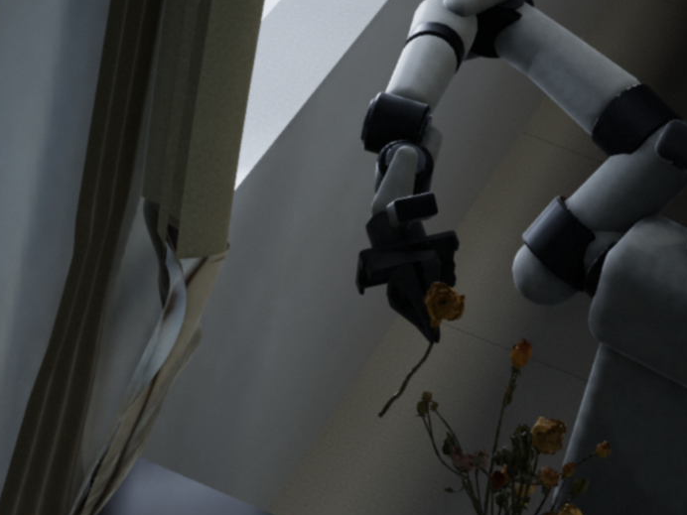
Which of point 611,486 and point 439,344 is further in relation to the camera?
point 439,344

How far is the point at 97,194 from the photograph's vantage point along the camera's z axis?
9.451 feet

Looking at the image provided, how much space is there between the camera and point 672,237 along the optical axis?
3.08m

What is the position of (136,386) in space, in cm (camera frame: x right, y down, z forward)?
(-20.9, 13.0, 288.5)

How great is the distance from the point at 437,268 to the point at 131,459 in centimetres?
39.6

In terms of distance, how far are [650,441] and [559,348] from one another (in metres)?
1.57

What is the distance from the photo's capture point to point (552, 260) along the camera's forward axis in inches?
122.83

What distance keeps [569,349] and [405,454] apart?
422mm

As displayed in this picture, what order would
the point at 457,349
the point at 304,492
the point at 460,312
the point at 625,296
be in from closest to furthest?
the point at 460,312 < the point at 625,296 < the point at 304,492 < the point at 457,349

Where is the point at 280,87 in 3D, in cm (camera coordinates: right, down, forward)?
(-7.9, -21.3, 359.2)

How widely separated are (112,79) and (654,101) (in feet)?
2.18

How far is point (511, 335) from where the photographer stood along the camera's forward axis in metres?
4.75

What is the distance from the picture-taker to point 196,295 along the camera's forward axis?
286.5 centimetres

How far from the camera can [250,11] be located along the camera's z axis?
8.814 ft

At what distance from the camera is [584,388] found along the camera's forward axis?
467.8 cm

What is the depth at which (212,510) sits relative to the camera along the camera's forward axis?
126.81 inches

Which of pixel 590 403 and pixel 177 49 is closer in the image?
pixel 177 49
